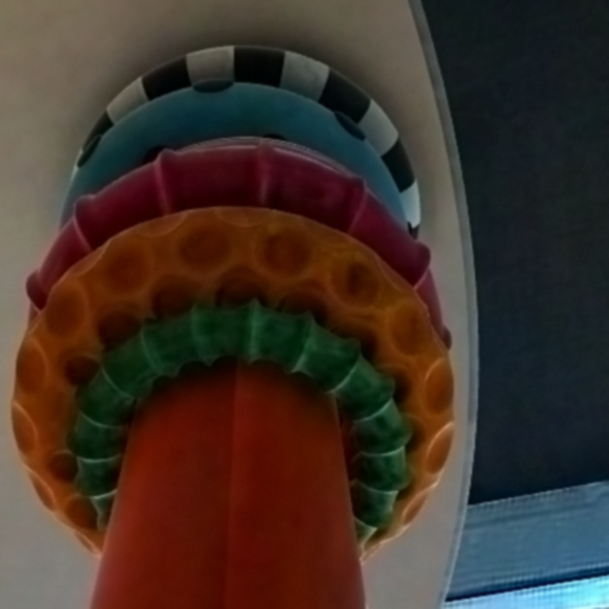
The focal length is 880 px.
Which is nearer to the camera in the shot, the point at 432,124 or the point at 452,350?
the point at 432,124

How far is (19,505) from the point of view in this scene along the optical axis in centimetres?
32.9

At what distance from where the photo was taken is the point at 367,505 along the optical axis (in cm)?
16.7

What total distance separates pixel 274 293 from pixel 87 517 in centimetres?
6.3

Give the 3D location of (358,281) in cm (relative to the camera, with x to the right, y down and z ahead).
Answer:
(1.0, -0.4, 16.1)

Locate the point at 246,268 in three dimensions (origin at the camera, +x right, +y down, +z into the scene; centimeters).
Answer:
(-1.0, -0.6, 15.4)

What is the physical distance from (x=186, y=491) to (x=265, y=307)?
0.137ft

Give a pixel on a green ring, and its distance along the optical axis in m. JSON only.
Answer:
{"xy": [387, 445], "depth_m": 0.159}

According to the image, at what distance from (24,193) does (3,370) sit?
66 millimetres

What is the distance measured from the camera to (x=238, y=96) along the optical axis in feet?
0.716

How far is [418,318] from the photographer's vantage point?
0.547 ft

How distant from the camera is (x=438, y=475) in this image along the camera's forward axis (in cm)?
18.0

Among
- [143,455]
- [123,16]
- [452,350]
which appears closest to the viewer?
[143,455]

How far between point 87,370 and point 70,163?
12.7 centimetres

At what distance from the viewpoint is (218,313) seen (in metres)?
0.152

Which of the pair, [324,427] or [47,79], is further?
[47,79]

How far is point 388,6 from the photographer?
25.5cm

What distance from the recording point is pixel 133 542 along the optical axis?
4.75 inches
